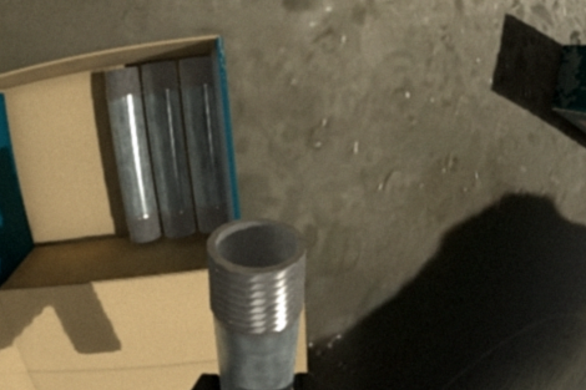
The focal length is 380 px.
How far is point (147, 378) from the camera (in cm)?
19.4
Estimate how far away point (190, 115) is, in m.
0.200
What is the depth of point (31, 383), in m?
0.186
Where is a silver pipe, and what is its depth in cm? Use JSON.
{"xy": [243, 294], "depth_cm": 6.7}
